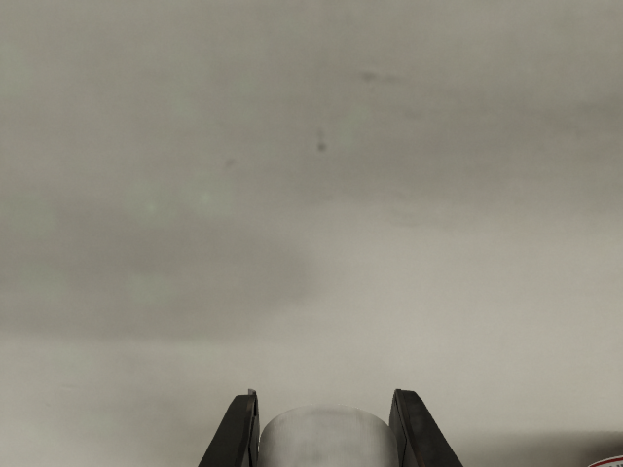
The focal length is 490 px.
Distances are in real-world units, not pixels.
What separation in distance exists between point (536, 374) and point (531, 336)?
0.064 ft

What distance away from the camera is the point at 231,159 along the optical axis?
12.5 centimetres

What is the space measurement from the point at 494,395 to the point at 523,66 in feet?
0.386

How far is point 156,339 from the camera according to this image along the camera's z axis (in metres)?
0.164

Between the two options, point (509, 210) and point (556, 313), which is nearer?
point (509, 210)

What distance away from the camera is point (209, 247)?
142 millimetres

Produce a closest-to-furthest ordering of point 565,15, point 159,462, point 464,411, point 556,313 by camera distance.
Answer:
point 565,15, point 556,313, point 464,411, point 159,462

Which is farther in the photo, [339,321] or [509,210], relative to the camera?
[339,321]

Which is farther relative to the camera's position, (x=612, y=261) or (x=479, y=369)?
(x=479, y=369)

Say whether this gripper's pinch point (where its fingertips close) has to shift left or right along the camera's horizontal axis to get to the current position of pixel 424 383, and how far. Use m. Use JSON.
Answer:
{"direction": "right", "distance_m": 0.037}

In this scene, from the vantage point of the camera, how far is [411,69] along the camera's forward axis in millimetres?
111

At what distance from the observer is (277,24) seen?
107 mm

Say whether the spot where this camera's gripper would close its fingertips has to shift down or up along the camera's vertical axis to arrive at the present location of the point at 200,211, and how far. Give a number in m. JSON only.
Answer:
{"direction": "up", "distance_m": 0.048}

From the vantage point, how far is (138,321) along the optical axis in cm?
16.0

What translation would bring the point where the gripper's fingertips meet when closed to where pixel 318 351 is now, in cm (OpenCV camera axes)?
(-0.1, -0.2, 5.3)

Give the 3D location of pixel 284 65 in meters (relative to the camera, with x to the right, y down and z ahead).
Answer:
(-0.006, -0.038, 0.112)

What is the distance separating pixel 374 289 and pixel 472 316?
33 mm

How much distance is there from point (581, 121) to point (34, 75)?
0.130 meters

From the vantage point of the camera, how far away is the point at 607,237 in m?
0.136

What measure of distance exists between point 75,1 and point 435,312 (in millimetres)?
127

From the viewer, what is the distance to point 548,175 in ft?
0.412

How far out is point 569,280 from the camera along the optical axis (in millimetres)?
145

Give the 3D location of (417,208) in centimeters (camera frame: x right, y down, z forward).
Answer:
(2.9, -0.7, 13.2)

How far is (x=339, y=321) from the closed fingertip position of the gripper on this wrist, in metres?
0.047

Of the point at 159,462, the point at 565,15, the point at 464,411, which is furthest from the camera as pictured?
the point at 159,462

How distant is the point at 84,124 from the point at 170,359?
8.6 centimetres

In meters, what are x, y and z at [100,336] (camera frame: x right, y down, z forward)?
(-0.071, 0.034, 0.164)
